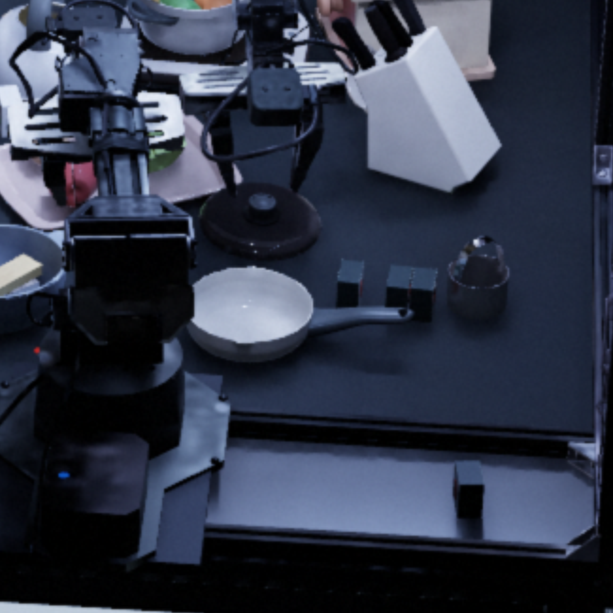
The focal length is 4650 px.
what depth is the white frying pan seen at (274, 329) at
4.19 metres

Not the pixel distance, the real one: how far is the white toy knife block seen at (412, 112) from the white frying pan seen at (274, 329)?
0.29 metres

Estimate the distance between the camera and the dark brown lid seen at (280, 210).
4.32 metres

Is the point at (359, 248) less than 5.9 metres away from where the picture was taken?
Yes

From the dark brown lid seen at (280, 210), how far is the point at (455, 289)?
0.21 metres

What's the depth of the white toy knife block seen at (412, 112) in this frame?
4.35 metres

